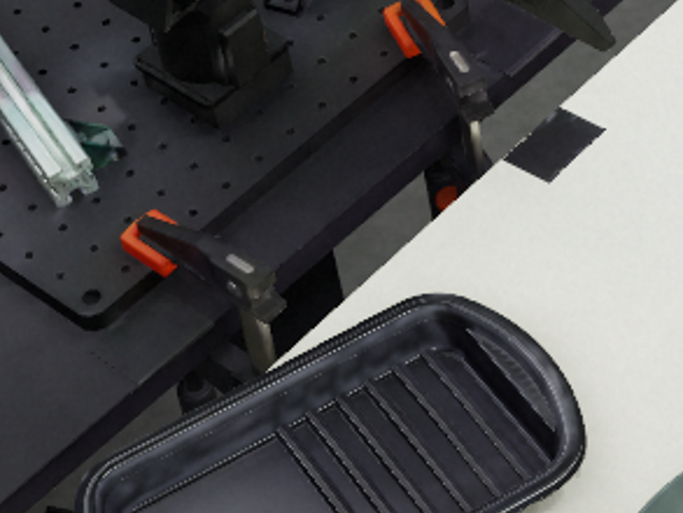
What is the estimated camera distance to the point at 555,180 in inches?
70.25

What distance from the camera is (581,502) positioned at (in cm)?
162.8

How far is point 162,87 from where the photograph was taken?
1.831 meters

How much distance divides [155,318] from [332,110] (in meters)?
0.164

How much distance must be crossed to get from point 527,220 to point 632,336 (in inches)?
4.15

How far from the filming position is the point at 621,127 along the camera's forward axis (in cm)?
180.5

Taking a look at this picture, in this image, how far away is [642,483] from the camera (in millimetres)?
1630

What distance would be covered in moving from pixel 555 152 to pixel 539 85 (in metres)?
1.175

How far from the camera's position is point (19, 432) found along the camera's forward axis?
1703 mm

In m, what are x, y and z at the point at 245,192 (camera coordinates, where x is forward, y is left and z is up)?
(1.780, 0.052, 0.035)

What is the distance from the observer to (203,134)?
181.5 centimetres

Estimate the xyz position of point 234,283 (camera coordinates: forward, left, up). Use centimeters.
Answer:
(170.0, 5.6, -1.4)

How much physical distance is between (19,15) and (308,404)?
351 millimetres

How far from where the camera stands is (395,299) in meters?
1.743

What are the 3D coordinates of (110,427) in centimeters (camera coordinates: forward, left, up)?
(171.2, 12.1, -9.0)

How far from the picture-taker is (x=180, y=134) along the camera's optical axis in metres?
1.818

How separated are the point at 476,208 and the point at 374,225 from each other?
1.101 meters
